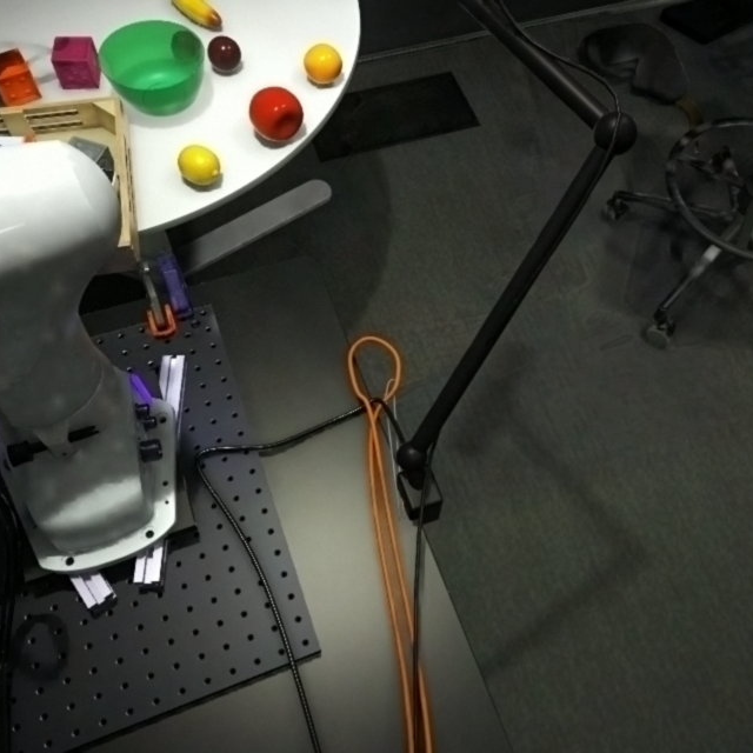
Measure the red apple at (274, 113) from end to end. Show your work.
Actual size ≈ 7.8 cm
Opposite edges: (257, 131), (293, 94)
Size in the image = √((293 − 257)² + (131 − 94)²) = 52 px
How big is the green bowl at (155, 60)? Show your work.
Actual size ≈ 14.8 cm
Opposite edges: (100, 68), (203, 68)
Size in the image = 203 − 100 = 103 px
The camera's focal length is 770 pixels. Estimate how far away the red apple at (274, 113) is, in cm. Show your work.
Depth = focal length × actual size ÷ size in the image = 770 × 7.8 ÷ 52 = 115.5 cm
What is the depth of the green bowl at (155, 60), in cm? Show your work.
Depth = focal length × actual size ÷ size in the image = 770 × 14.8 ÷ 103 = 110.6 cm
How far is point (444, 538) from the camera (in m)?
1.673
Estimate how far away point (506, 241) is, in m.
2.086
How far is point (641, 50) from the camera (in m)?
2.421
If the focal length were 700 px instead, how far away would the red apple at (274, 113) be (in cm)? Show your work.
Depth = focal length × actual size ÷ size in the image = 700 × 7.8 ÷ 52 = 105.0 cm
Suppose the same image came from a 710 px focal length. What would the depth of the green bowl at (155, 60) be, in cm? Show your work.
Depth = focal length × actual size ÷ size in the image = 710 × 14.8 ÷ 103 = 102.0 cm
